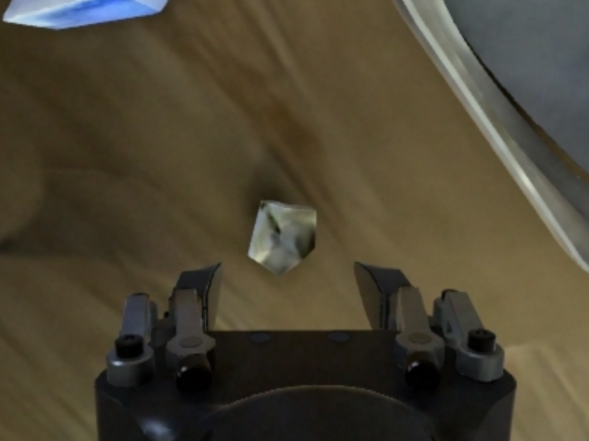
nearer item, the small rubbish scrap located at (286, 237) vs the surface at (267, 352) - The surface at (267, 352).
camera depth of the surface at (442, 315) - 6.4 in.
distance camera to the surface at (97, 66) - 10.7 in.
the small rubbish scrap located at (286, 237) to the surface at (97, 66) dist - 5.0 in.
